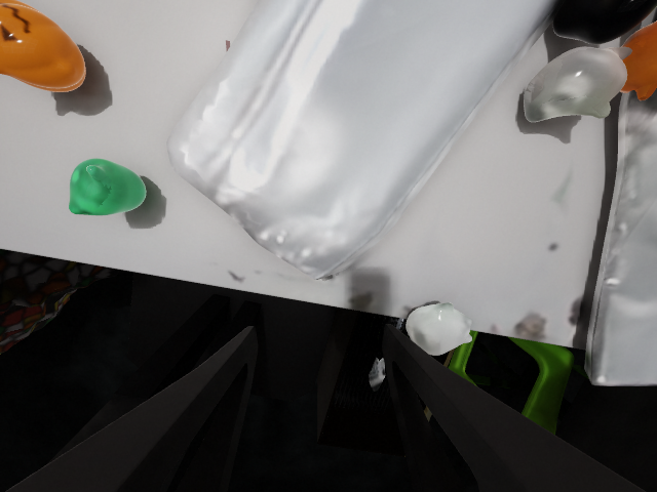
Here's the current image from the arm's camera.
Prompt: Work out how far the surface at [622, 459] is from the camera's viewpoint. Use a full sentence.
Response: From where the picture was taken, the surface at [622, 459] is about 43.7 centimeters away.

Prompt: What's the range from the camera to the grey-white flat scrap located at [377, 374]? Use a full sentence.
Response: The estimated depth of the grey-white flat scrap located at [377, 374] from the camera is 56.5 centimeters.

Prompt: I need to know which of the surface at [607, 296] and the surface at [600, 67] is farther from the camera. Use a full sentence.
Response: Of the surface at [607, 296] and the surface at [600, 67], the one sitting further away is the surface at [607, 296].

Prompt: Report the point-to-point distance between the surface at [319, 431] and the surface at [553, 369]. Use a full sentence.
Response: A straight line from the surface at [319, 431] to the surface at [553, 369] would be 54.8 centimeters long.

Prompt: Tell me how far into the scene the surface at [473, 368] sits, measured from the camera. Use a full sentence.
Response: From where the picture was taken, the surface at [473, 368] is about 110.1 centimeters away.

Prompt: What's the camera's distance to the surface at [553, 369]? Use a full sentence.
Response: Along the camera's viewing axis, the surface at [553, 369] is 46.5 centimeters out.

